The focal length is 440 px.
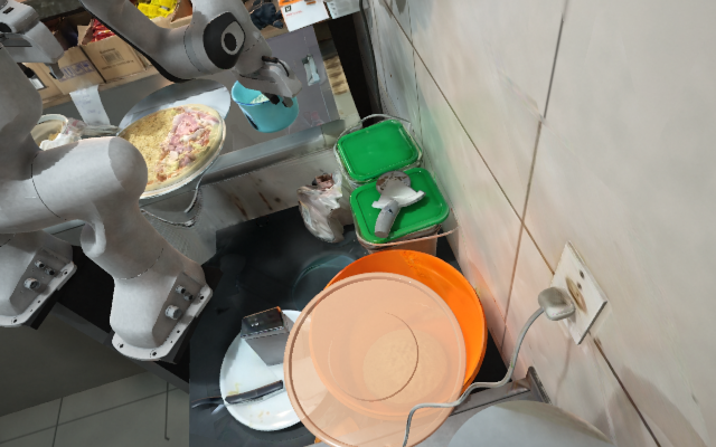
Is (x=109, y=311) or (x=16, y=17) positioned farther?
(x=109, y=311)

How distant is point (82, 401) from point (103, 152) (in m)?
1.641

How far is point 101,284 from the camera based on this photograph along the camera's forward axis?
1.112 m

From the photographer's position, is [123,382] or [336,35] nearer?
[336,35]

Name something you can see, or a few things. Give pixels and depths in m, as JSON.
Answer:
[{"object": "utensil", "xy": [394, 196], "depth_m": 0.947}]

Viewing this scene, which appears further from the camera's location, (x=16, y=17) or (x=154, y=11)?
(x=154, y=11)

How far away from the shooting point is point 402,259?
920 millimetres

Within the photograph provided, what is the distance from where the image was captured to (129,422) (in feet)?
5.612

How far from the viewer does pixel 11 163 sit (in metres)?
0.597

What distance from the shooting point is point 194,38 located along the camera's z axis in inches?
31.46

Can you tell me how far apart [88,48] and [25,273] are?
1.982ft

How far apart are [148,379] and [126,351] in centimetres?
111.6

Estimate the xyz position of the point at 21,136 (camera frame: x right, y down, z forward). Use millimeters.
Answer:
(-449, -116, 586)

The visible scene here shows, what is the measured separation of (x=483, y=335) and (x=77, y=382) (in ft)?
5.684

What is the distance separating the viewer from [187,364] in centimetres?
146.8

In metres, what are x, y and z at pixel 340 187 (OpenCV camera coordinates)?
(-0.043, -0.090, 1.087)

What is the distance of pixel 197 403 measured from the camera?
0.937 meters

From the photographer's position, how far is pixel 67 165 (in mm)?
611
